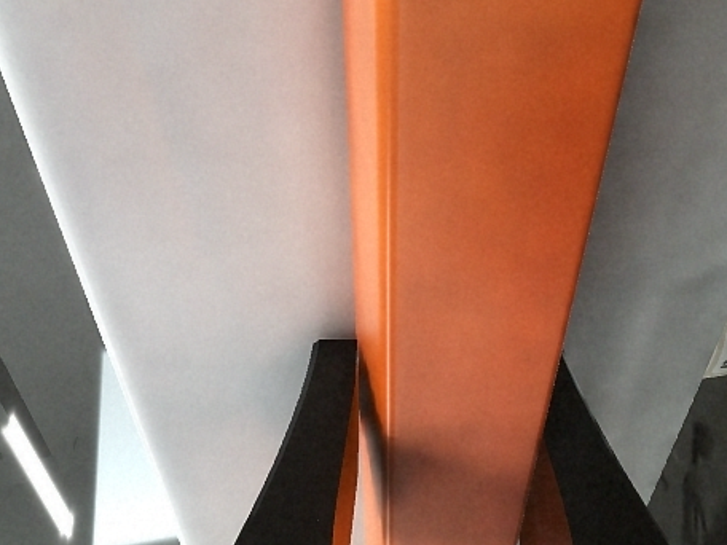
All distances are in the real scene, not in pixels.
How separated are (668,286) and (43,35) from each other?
0.099 meters

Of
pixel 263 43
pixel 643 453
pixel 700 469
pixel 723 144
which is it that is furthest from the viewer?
pixel 700 469

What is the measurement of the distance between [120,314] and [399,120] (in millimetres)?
60

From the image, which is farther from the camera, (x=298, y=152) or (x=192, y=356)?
(x=192, y=356)

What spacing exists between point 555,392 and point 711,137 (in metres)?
0.041

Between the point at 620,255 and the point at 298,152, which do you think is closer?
the point at 298,152

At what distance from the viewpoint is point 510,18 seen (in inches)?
2.63

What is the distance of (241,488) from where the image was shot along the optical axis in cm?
15.6

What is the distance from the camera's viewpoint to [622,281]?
0.434ft

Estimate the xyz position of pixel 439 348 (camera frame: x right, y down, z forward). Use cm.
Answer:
(0.9, 0.9, 9.8)

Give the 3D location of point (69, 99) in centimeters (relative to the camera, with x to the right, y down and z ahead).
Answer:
(-3.2, -1.9, 9.3)

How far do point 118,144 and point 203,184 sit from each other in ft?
0.037

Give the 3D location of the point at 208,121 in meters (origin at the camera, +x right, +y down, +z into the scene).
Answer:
(-0.018, -0.018, 0.098)

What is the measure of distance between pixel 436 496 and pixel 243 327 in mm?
37

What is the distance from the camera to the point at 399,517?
0.419 feet

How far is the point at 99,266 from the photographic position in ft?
0.365

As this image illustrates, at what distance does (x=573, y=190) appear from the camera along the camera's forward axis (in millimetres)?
79

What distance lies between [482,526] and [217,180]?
0.065 metres

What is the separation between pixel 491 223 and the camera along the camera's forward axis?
0.083 meters

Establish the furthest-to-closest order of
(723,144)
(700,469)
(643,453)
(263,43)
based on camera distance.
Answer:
1. (700,469)
2. (643,453)
3. (723,144)
4. (263,43)

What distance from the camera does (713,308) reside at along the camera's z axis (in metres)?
0.142

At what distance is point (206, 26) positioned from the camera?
9.0 centimetres

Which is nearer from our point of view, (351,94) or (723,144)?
(351,94)
